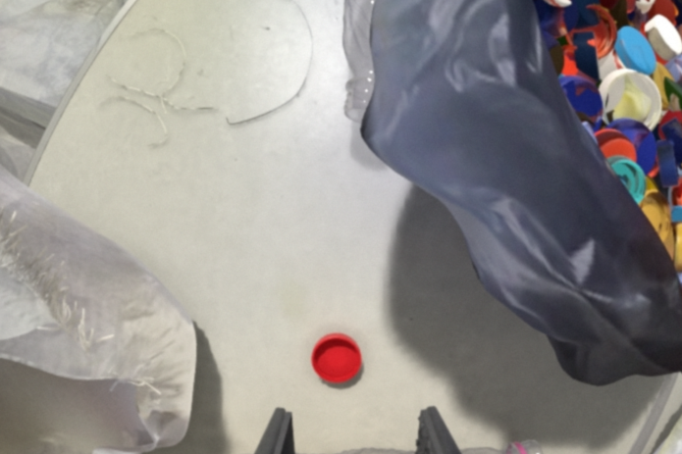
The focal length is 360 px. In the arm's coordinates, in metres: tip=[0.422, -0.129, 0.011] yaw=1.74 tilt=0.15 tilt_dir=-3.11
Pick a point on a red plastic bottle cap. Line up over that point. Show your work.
Red plastic bottle cap: pixel (335, 361)
Spot straight below the gripper: (349, 365)
Error right in the picture ≈ -0.010 m
Error up in the picture ≈ 0.004 m
Picture right, in the arm's axes = (cos(yaw), sin(yaw)) = (cos(1.74), sin(1.74)) = (-0.168, 0.986)
Picture up, in the arm's axes = (-sin(yaw), cos(yaw)) = (-0.986, -0.168)
Move = error right × picture right + error up × picture up = -0.010 × (-0.168, 0.986) + 0.004 × (-0.986, -0.168) = (-0.002, -0.011) m
Goal = tip + move = (0.422, -0.129) + (-0.002, -0.011) = (0.420, -0.140) m
Length of the move = √((-0.002)² + (-0.011)²) = 0.011 m
Lined up before moving (within 0.02 m)? 0.011 < 0.02, so yes
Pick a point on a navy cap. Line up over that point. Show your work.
Navy cap: pixel (667, 176)
Spot straight below the gripper: (349, 365)
Error right in the picture ≈ 0.164 m
Error up in the picture ≈ 0.104 m
Picture right, in the arm's axes = (cos(yaw), sin(yaw)) = (cos(1.74), sin(1.74)) = (-0.168, 0.986)
Picture up, in the arm's axes = (-sin(yaw), cos(yaw)) = (-0.986, -0.168)
Move = error right × picture right + error up × picture up = 0.164 × (-0.168, 0.986) + 0.104 × (-0.986, -0.168) = (-0.130, 0.144) m
Goal = tip + move = (0.422, -0.129) + (-0.130, 0.144) = (0.292, 0.015) m
Length of the move = √((-0.130)² + 0.144²) = 0.194 m
Lined up before moving (within 0.02 m)? 0.194 ≥ 0.02, so no
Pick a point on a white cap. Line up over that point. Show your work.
White cap: pixel (664, 40)
Spot straight below the gripper: (349, 365)
Error right in the picture ≈ 0.180 m
Error up in the picture ≈ 0.182 m
Picture right, in the arm's axes = (cos(yaw), sin(yaw)) = (cos(1.74), sin(1.74)) = (-0.168, 0.986)
Picture up, in the arm's axes = (-sin(yaw), cos(yaw)) = (-0.986, -0.168)
Move = error right × picture right + error up × picture up = 0.180 × (-0.168, 0.986) + 0.182 × (-0.986, -0.168) = (-0.210, 0.147) m
Goal = tip + move = (0.422, -0.129) + (-0.210, 0.147) = (0.212, 0.018) m
Length of the move = √((-0.210)² + 0.147²) = 0.256 m
Lined up before moving (within 0.02 m)? 0.256 ≥ 0.02, so no
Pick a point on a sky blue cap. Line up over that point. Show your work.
Sky blue cap: pixel (636, 43)
Spot straight below the gripper: (349, 365)
Error right in the picture ≈ 0.153 m
Error up in the picture ≈ 0.175 m
Picture right, in the arm's axes = (cos(yaw), sin(yaw)) = (cos(1.74), sin(1.74)) = (-0.168, 0.986)
Picture up, in the arm's axes = (-sin(yaw), cos(yaw)) = (-0.986, -0.168)
Move = error right × picture right + error up × picture up = 0.153 × (-0.168, 0.986) + 0.175 × (-0.986, -0.168) = (-0.198, 0.121) m
Goal = tip + move = (0.422, -0.129) + (-0.198, 0.121) = (0.224, -0.008) m
Length of the move = √((-0.198)² + 0.121²) = 0.232 m
Lined up before moving (within 0.02 m)? 0.232 ≥ 0.02, so no
